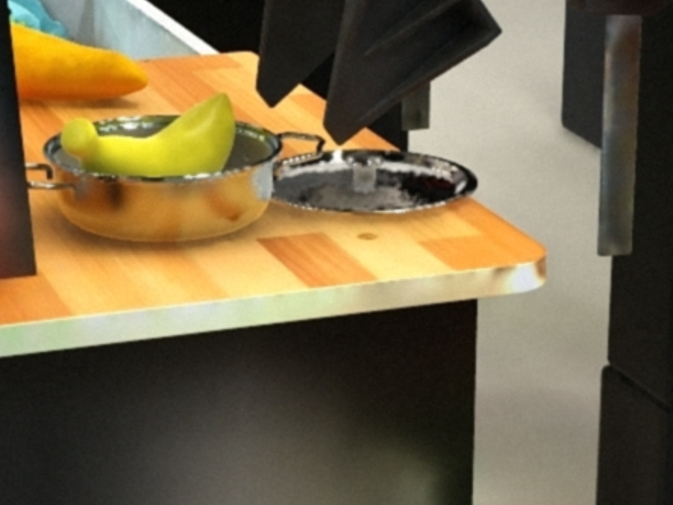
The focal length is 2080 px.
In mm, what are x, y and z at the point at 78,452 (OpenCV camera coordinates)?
(-102, 79, 826)

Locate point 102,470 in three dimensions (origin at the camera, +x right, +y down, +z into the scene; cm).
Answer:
(-9.3, 8.7, 83.2)

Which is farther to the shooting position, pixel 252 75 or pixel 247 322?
pixel 252 75

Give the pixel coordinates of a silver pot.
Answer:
[153, 199]

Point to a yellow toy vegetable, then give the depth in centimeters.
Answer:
(111, 72), 104.5 centimeters

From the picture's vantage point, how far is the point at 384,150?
95.5cm

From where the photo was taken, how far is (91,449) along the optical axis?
2.716ft

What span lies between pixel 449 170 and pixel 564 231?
5.944 feet

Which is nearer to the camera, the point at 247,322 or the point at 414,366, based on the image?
the point at 247,322

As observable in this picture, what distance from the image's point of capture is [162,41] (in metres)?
1.30

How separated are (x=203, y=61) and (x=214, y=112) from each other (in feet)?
0.90

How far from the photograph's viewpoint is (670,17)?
116.8 centimetres

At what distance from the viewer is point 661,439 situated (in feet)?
4.03

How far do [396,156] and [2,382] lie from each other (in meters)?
0.23

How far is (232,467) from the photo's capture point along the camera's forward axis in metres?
0.85

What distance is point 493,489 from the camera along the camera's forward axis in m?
1.97

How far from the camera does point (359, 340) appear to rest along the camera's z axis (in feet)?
2.81

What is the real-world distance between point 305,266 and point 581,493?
1.20 meters

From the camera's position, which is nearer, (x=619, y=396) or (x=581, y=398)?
(x=619, y=396)
